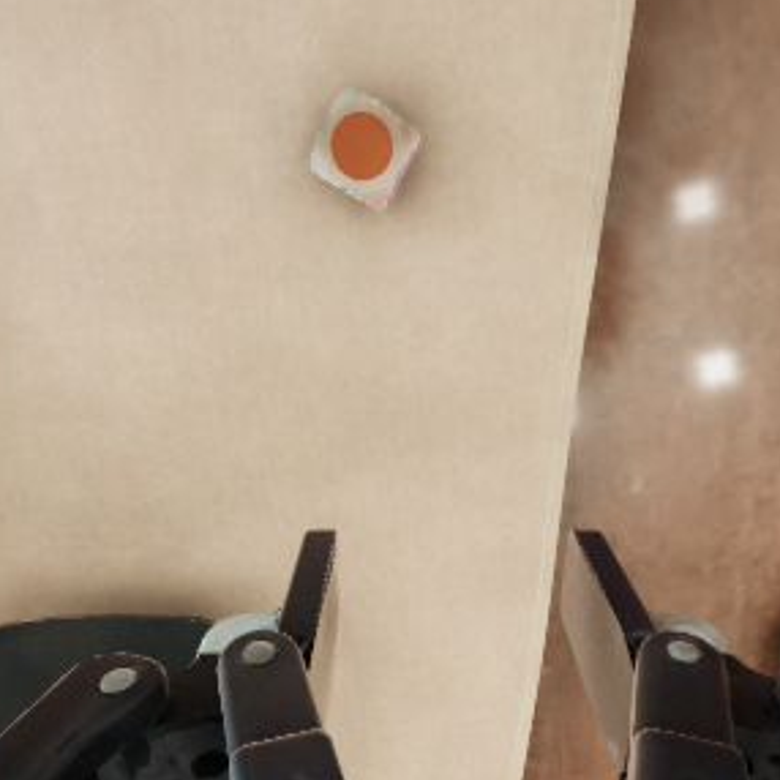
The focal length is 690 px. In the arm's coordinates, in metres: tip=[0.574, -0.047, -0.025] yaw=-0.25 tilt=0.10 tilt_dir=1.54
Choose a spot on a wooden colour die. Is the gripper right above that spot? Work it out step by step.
Wooden colour die: pixel (358, 143)
Going straight down, the gripper lands at: (442, 467)
Error right in the image ~ -0.022 m
Error up in the image ~ 0.088 m
Image right, in the arm's axes = (cos(yaw), sin(yaw)) = (cos(-0.25), sin(-0.25)) = (0.969, -0.247)
Image up, in the arm's axes = (-sin(yaw), cos(yaw)) = (0.247, 0.969)
Move = error right * image right + error up * image up = -0.022 * (0.969, -0.247) + 0.088 * (0.247, 0.969) = (0.000, 0.091) m
Goal = tip + move = (0.574, -0.047) + (0.000, 0.091) = (0.574, 0.044) m
Distance to move = sqrt(0.000**2 + 0.091**2) = 0.091 m
Lined up (within 0.02 m)? 0.091 >= 0.02, so no
